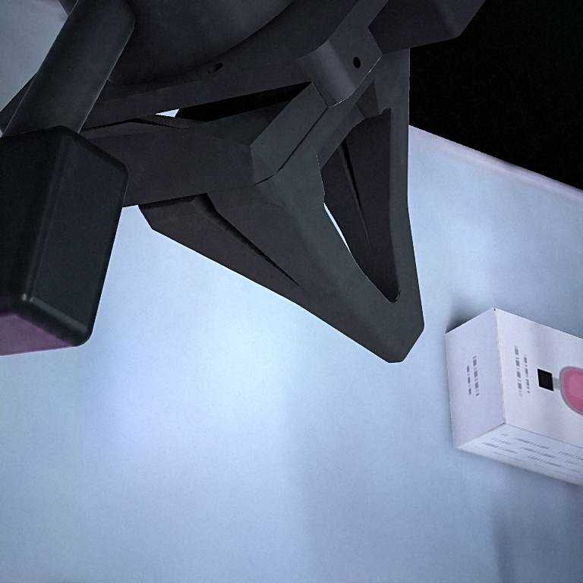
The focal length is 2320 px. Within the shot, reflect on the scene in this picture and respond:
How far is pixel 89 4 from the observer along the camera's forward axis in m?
0.50

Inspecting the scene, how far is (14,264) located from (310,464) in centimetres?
37.1

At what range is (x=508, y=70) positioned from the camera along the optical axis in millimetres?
2256

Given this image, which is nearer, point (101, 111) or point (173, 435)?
point (101, 111)

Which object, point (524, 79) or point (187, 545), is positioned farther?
point (524, 79)

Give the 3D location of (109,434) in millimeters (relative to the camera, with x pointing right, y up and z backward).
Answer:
(-60, -47, -761)

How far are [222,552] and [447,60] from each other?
1467 mm

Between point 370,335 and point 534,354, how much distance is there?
0.32 meters

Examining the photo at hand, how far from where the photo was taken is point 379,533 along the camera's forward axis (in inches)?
32.53

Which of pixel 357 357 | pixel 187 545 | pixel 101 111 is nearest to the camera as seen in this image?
pixel 101 111

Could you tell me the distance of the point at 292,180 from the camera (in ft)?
1.69

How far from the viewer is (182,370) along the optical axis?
793 mm

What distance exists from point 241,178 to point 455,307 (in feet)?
1.29

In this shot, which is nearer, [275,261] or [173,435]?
[275,261]

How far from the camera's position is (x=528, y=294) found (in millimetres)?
933

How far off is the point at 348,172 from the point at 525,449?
12.79 inches

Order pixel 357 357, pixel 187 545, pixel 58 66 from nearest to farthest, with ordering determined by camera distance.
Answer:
pixel 58 66
pixel 187 545
pixel 357 357

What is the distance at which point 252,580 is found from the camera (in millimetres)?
778

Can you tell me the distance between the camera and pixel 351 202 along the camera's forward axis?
57.0cm

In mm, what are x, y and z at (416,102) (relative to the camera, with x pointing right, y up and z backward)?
(115, 174, -2144)

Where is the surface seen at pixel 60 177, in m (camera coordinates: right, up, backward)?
(-0.046, 0.023, -0.464)

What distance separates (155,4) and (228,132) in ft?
0.11

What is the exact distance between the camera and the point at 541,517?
2.911 feet
